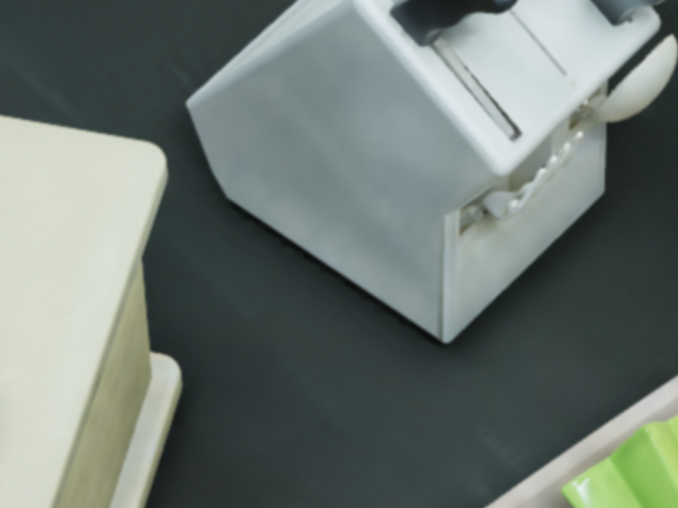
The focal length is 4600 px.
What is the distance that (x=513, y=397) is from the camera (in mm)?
1325

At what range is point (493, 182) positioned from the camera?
1.25m

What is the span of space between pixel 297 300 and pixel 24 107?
0.11 m

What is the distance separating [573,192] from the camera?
4.401 ft

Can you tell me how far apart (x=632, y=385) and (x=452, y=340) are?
5.4 centimetres

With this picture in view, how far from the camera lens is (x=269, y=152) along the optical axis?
132.6cm

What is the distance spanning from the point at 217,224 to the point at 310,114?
0.267ft

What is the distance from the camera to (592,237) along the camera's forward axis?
135.7 centimetres

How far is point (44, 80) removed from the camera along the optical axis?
1399mm

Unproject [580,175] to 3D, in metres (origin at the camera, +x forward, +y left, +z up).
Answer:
(1.339, -0.070, 0.023)

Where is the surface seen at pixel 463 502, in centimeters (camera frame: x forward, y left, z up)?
(130.4, -3.5, -7.0)

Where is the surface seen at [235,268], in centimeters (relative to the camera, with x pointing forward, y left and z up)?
(135.5, 3.0, -0.4)

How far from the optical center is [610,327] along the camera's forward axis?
1.34m

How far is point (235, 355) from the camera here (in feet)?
4.38

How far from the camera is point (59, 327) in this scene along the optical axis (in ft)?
3.96
